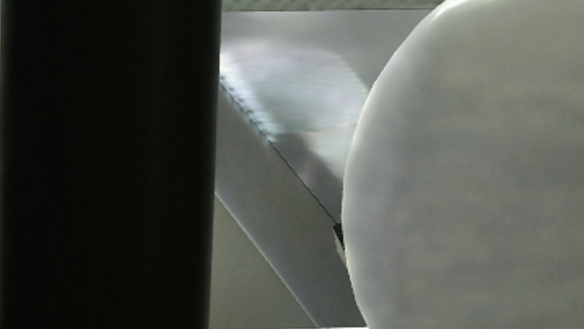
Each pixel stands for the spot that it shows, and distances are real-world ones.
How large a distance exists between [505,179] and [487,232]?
0.038 feet

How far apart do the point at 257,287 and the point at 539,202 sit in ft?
8.431

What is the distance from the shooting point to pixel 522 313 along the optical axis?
82.9 centimetres

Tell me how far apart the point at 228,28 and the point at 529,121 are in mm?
2667

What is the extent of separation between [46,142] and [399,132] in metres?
0.273

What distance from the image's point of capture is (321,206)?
9.867 feet

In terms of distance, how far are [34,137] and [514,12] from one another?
0.941ft

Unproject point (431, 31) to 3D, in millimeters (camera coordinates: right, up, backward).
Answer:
(30, 29, -854)

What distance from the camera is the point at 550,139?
32.50 inches

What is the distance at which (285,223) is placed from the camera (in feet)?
10.272

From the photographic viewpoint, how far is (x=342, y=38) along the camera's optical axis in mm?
3449

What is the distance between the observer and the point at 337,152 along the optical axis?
10.270 ft

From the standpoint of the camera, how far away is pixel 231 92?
10.830 ft

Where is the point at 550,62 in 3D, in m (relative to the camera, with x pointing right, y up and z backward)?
(0.055, 0.022, -0.835)

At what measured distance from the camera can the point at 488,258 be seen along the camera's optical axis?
829mm

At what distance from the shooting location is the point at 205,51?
0.579 m

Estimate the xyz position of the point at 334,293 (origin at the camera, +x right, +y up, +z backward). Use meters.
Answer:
(0.032, -0.098, -2.986)
